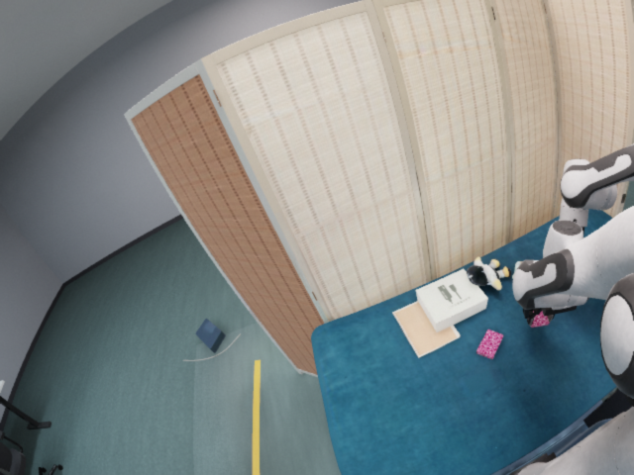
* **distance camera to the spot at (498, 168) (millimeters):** 1014
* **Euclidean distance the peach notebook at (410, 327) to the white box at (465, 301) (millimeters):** 201
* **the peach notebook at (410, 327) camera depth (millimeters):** 952
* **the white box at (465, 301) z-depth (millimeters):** 881
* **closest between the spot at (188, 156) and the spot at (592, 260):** spot at (592, 260)
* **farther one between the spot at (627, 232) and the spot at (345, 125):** spot at (345, 125)
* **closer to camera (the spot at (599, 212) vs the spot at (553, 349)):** spot at (553, 349)
